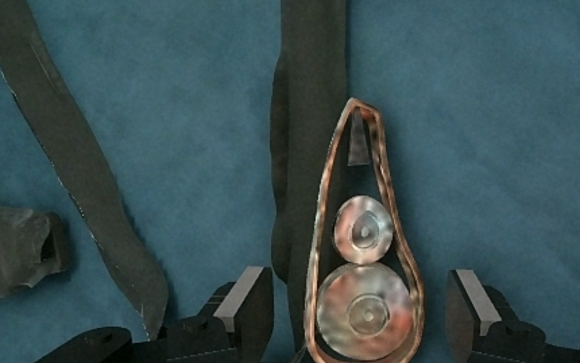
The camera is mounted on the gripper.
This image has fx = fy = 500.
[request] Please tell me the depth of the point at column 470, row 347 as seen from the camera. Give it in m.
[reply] 0.113
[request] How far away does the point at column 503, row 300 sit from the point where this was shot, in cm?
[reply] 12.8
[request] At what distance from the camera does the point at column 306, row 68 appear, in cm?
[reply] 17.2
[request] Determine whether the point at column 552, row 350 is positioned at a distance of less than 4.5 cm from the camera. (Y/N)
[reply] N
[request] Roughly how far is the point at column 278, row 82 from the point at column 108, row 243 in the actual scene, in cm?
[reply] 9.8
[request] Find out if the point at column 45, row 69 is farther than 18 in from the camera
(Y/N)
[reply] N
